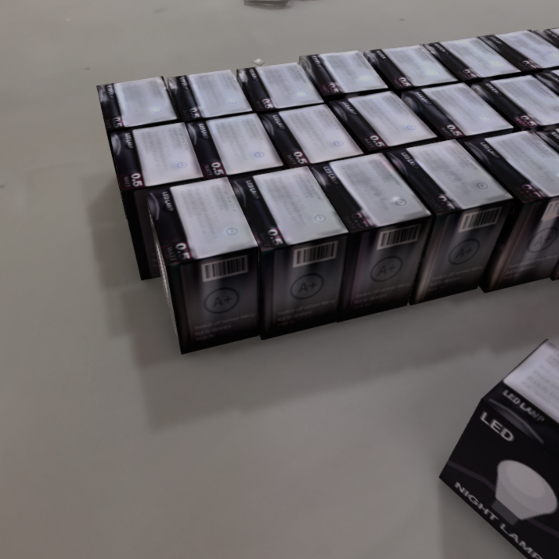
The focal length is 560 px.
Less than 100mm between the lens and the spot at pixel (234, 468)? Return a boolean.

False

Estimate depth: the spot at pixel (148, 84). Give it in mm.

~318mm

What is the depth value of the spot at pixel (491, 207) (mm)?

~251mm

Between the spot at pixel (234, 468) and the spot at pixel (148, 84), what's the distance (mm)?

~216mm

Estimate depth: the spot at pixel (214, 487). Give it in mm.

~218mm

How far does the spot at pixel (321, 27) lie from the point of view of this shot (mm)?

~524mm

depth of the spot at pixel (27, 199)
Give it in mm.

~339mm

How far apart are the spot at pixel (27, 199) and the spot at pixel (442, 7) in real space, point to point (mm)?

~435mm

